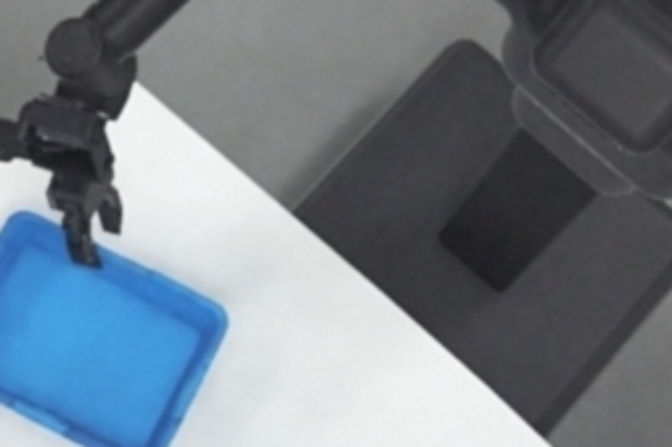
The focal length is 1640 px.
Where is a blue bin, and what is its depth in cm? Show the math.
Position in the image: (106, 378)
Edges: (37, 424), (122, 256)
Apparent span = √((122 − 37)² + (424 − 256)²) = 188 px
Real span ≈ 24.2 cm
Distance = focal length × real span ÷ apparent span = 1640 × 24.2 ÷ 188 = 211.1 cm
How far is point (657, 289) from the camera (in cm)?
279.7
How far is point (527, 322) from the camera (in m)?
2.751
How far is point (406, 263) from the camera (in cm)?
275.7
